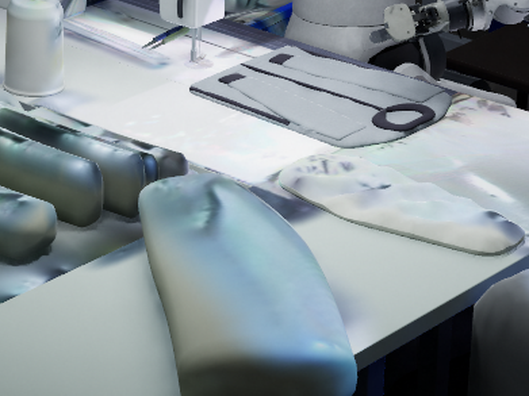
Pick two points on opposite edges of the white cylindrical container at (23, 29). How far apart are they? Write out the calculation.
Physical size ~ 9.4 cm
Opposite edges: (5, 44), (63, 44)
Size in the image = 63 - 5 = 58 px
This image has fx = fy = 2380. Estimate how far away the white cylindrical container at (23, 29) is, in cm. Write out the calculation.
Distance from the camera = focal length * physical size / size in the image = 2380 * 9.4 / 58 = 385.7 cm
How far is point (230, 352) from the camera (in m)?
2.90
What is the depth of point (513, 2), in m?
3.88
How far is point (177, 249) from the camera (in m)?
3.19
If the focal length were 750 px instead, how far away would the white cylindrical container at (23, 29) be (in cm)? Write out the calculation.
Distance from the camera = focal length * physical size / size in the image = 750 * 9.4 / 58 = 121.6 cm
